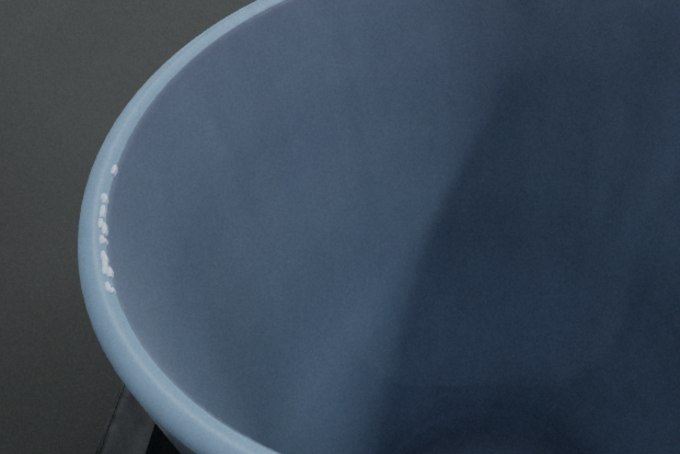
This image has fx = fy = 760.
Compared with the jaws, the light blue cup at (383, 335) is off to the left.
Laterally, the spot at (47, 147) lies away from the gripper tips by 130 mm left.
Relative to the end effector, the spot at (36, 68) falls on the left.
